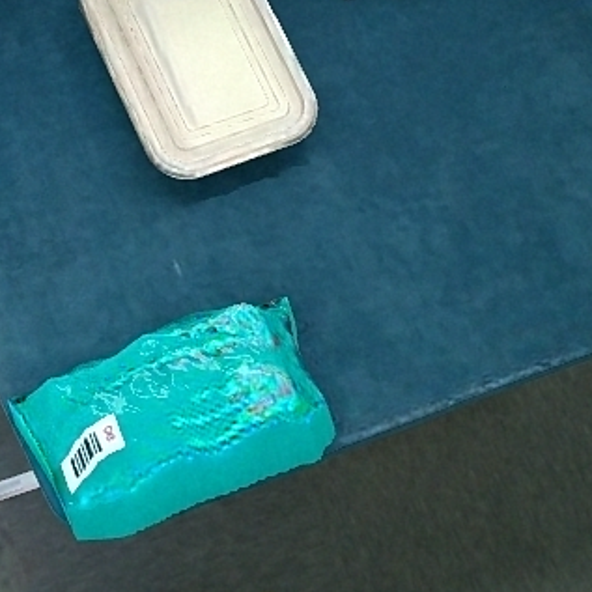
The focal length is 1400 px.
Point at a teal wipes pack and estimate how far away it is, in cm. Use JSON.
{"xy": [219, 430], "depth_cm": 91.9}
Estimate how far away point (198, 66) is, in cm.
100.4
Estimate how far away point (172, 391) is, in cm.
91.0
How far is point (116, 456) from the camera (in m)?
0.91
